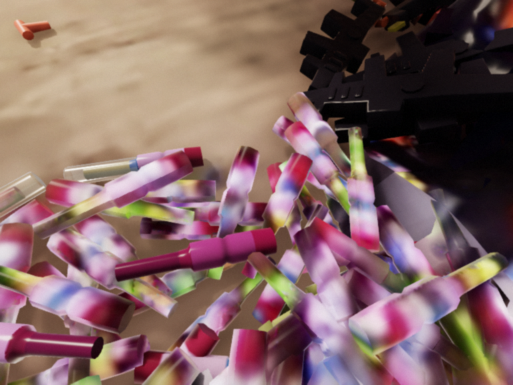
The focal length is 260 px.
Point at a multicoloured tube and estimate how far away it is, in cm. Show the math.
Position in the image: (248, 156)
Edges: (225, 189), (248, 196)
Apparent size = sqrt((248 - 225)^2 + (196 - 189)^2) = 24 px
Real size: about 1.0 cm
Distance = focal length * real size / apparent size = 260 * 1.0 / 24 = 10.8 cm
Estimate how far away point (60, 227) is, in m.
0.09
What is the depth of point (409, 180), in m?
0.12
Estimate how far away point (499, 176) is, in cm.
10.3
